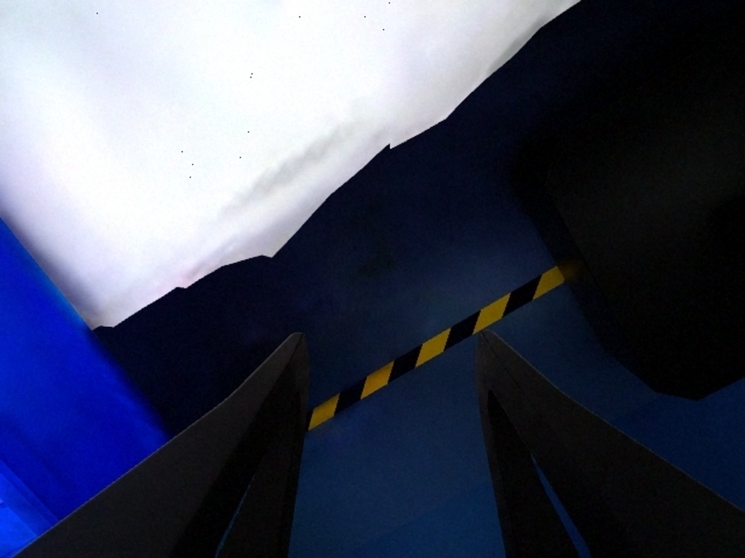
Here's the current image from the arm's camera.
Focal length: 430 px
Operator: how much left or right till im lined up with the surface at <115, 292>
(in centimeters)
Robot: left: 14.8cm
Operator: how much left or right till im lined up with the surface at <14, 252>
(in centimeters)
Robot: left: 19.0cm
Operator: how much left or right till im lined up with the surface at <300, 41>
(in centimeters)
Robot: left: 4.1cm
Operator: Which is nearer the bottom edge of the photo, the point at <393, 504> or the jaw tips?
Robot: the point at <393, 504>
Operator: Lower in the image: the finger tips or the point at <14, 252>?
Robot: the finger tips
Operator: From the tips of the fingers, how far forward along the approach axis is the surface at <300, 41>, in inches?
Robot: 5.8in
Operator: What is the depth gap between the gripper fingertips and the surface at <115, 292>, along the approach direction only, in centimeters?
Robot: 10.5cm
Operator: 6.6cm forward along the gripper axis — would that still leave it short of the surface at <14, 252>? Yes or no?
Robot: yes
